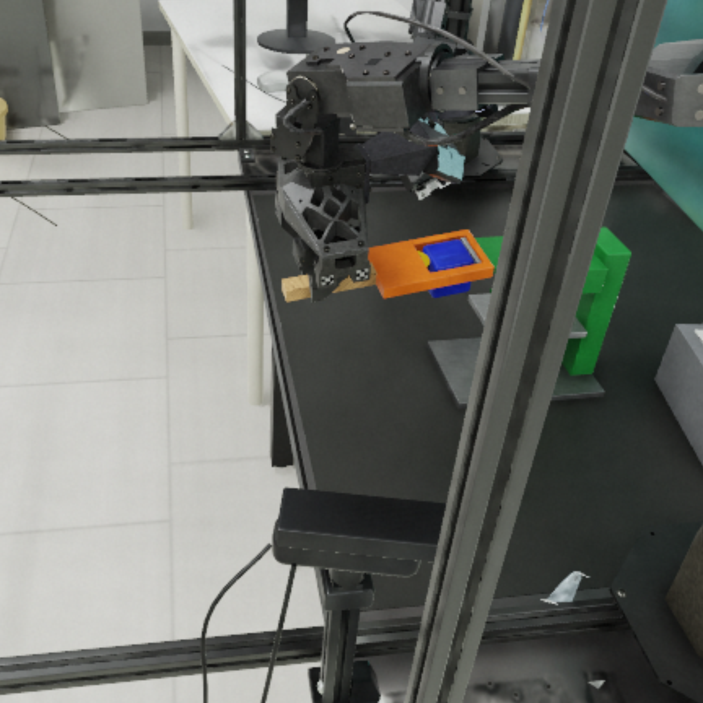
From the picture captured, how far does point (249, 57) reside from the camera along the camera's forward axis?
1939 mm

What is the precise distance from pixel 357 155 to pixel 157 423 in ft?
4.508

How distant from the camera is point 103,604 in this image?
4.928 feet

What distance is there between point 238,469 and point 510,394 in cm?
161.3

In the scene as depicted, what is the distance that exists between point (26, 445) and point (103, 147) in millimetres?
790

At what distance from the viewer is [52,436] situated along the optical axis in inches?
73.20

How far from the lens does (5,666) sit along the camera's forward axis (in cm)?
58.7

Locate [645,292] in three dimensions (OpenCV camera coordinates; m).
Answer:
(0.402, -0.081, 1.138)

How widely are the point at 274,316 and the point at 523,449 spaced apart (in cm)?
76.7

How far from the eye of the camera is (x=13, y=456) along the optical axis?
1.797 metres

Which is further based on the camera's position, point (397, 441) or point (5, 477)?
point (5, 477)

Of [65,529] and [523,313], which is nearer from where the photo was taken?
[523,313]

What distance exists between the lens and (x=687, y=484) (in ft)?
2.733

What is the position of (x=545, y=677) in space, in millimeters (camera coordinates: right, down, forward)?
(153, 257, 641)

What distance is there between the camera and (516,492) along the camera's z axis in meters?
0.290

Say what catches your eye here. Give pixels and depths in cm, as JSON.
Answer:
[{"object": "blue block", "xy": [453, 251], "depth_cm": 80.2}]

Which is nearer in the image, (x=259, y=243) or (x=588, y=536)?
(x=588, y=536)

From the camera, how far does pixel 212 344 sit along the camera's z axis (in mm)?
2206
